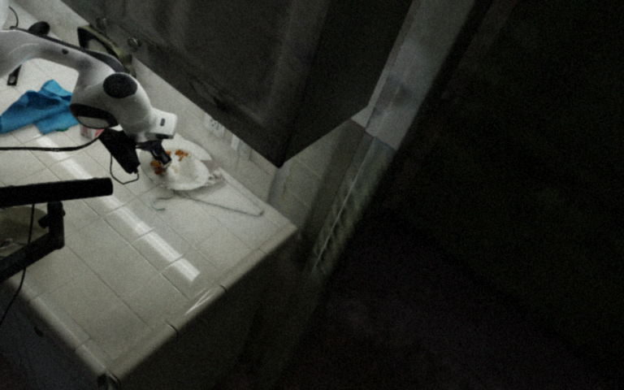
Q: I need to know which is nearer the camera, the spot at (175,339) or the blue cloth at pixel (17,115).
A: spot at (175,339)
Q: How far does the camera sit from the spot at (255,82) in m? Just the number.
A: 0.83
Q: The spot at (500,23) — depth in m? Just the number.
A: 2.11
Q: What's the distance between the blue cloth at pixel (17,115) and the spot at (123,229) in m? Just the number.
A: 0.48
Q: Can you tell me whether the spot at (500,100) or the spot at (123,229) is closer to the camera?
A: spot at (123,229)
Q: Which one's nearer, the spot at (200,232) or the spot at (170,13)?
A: spot at (170,13)
